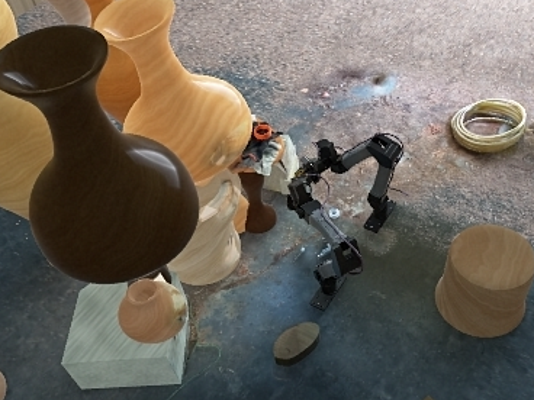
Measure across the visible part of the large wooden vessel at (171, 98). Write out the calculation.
Real size ≈ 65.2 cm
Edge pixels: (106, 7), (223, 170)
Size in pixels = √((223 - 106)² + (170 - 7)²) = 201 px
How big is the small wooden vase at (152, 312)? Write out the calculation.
Real size ≈ 22.7 cm
Edge pixels: (123, 297), (182, 327)
Size in pixels = √((182 - 123)² + (327 - 297)²) = 66 px
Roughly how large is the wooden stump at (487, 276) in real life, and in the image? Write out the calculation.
Real size ≈ 42.4 cm
Edge pixels: (468, 334), (504, 227)
Size in pixels = √((504 - 468)² + (334 - 227)²) = 113 px
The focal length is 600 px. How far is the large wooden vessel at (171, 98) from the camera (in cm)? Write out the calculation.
Depth = focal length · real size / size in pixels = 600 · 65.2 / 201 = 194.6 cm
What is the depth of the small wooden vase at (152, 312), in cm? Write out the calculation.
Depth = focal length · real size / size in pixels = 600 · 22.7 / 66 = 206.4 cm
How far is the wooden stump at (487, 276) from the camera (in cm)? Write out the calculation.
Depth = focal length · real size / size in pixels = 600 · 42.4 / 113 = 225.1 cm
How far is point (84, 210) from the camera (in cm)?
169.3
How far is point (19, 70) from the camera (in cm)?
154.1
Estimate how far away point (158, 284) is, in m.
2.08
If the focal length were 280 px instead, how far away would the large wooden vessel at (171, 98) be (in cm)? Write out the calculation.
Depth = focal length · real size / size in pixels = 280 · 65.2 / 201 = 90.8 cm
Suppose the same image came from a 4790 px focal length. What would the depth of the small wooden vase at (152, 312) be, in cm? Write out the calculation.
Depth = focal length · real size / size in pixels = 4790 · 22.7 / 66 = 1647.5 cm
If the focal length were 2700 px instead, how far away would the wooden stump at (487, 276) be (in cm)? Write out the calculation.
Depth = focal length · real size / size in pixels = 2700 · 42.4 / 113 = 1013.1 cm
